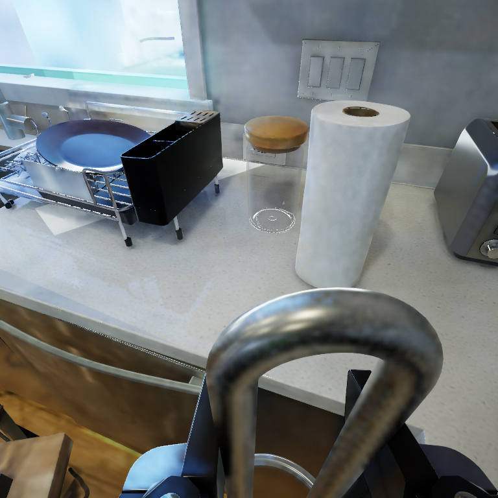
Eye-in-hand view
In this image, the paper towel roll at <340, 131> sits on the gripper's right.
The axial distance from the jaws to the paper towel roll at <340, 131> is 0.291m.
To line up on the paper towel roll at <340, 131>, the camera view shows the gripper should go up.
